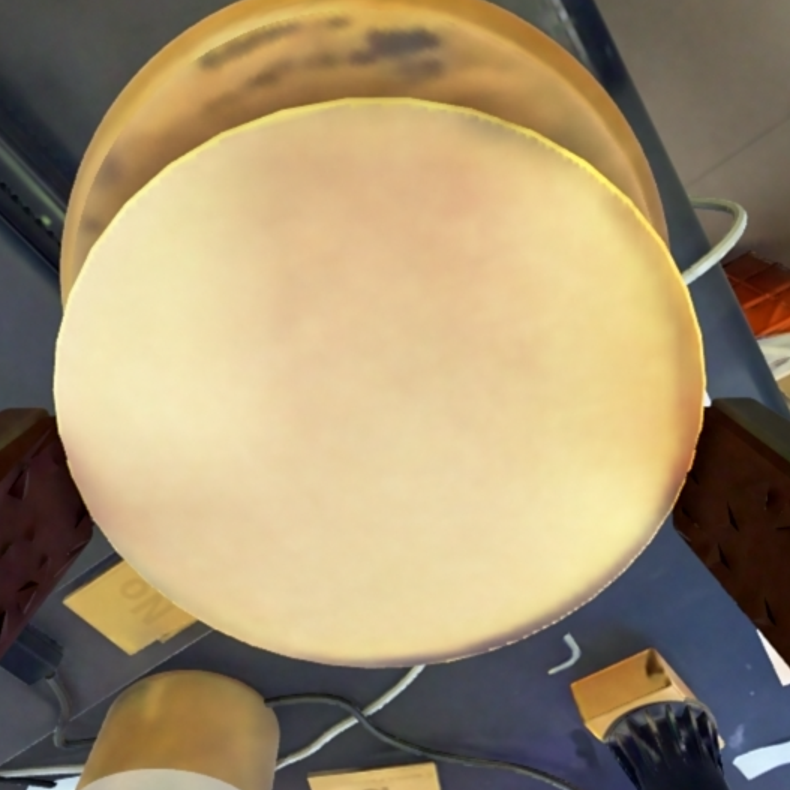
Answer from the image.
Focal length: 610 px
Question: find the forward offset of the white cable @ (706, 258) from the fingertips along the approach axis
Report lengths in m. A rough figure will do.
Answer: 0.13 m.

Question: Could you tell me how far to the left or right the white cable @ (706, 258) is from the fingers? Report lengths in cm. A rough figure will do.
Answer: Right 10 cm.

